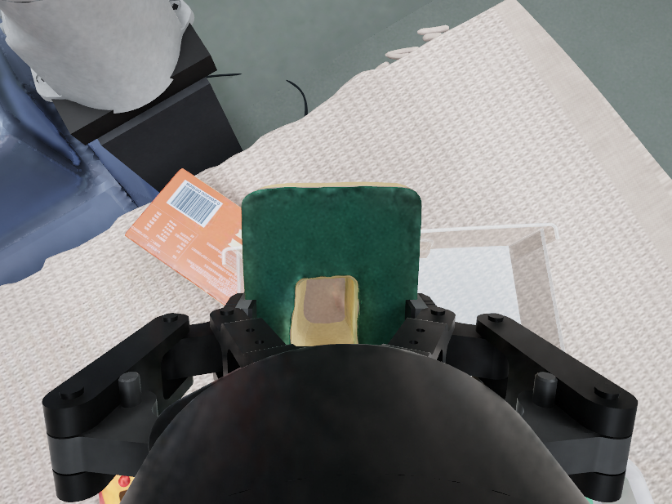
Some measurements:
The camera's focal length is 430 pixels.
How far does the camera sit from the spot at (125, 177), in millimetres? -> About 685 millimetres.
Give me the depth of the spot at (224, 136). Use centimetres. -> Estimated at 60.1 centimetres.
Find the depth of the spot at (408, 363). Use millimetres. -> Close to 63 millimetres.
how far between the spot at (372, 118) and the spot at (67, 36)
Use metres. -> The distance is about 0.297 metres.
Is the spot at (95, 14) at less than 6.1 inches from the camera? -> no
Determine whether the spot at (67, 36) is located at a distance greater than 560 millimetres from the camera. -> no
